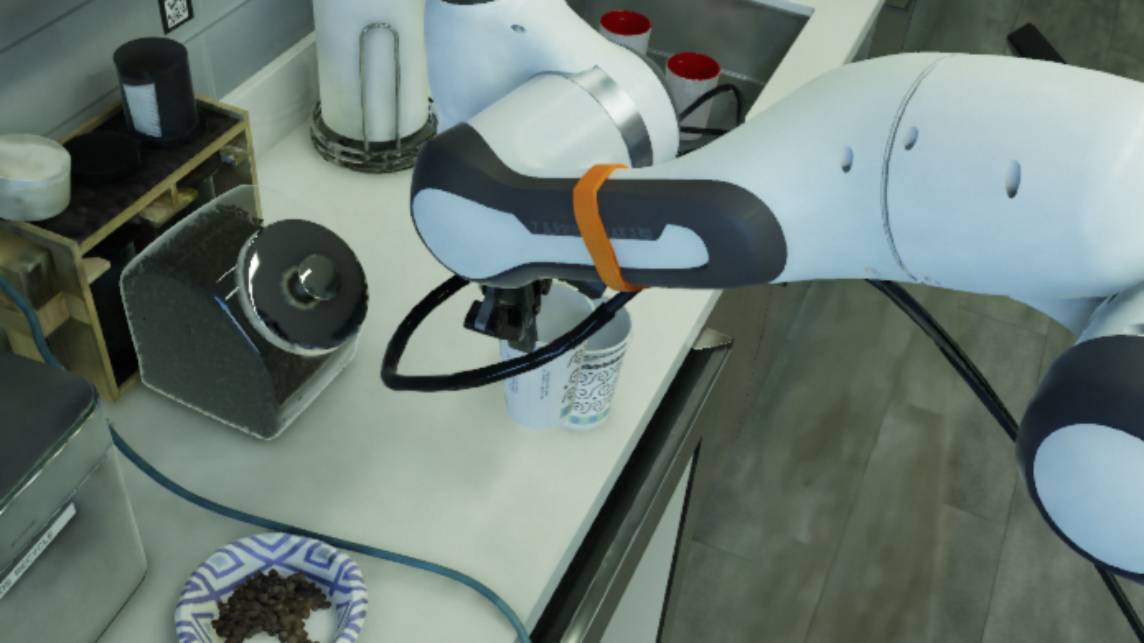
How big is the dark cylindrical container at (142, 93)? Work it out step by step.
True size ≈ 11.0 cm
Opposite edges: (152, 36), (166, 148)
Size in pixels = sqrt((166 - 152)^2 + (148 - 36)^2) = 113 px
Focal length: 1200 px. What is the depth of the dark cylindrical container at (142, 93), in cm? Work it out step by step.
Distance = focal length * true size / size in pixels = 1200 * 11.0 / 113 = 116.8 cm
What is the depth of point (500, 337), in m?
0.909
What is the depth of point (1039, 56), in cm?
121.9
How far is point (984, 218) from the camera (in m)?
0.504
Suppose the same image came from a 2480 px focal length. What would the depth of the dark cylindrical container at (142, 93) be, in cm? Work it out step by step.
Distance = focal length * true size / size in pixels = 2480 * 11.0 / 113 = 241.4 cm
